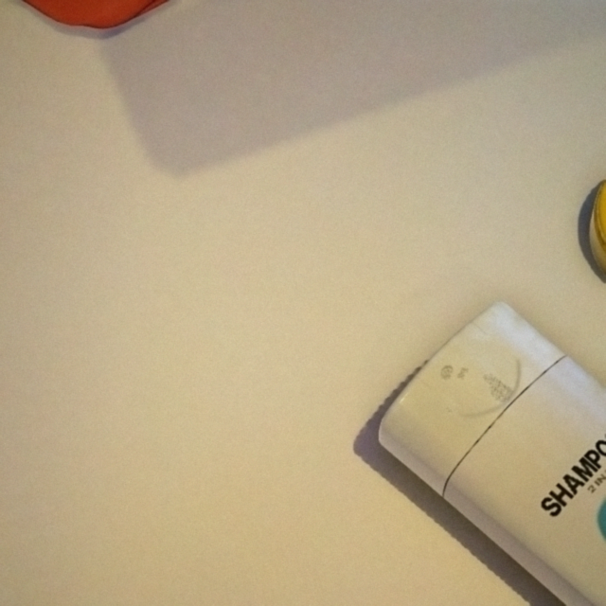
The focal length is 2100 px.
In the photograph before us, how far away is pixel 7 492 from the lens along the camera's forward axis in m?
0.524

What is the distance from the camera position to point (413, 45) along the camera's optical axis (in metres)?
0.582

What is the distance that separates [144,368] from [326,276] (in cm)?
5.4

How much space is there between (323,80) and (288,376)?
89 millimetres

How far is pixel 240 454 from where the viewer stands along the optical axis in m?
0.530

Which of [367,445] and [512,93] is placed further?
[512,93]

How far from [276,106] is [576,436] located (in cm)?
13.2

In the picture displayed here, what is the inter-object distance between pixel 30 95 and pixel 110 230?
47mm

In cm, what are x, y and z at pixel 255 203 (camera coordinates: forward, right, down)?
(56.0, -1.3, -2.7)

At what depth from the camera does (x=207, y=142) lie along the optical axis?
568 millimetres

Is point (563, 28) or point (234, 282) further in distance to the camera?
point (563, 28)

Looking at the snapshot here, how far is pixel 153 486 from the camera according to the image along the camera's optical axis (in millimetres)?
526

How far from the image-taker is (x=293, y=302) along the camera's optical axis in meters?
0.548

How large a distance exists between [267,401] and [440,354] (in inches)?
2.03

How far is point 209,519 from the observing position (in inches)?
20.56

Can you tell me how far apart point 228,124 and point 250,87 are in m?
0.013

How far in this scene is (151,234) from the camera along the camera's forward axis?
555 mm

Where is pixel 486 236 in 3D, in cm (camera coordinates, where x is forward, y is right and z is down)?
(55.8, 4.9, -1.8)

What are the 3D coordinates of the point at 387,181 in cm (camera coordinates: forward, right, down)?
(56.4, 2.3, -3.3)

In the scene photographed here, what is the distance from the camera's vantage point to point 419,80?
57.8cm
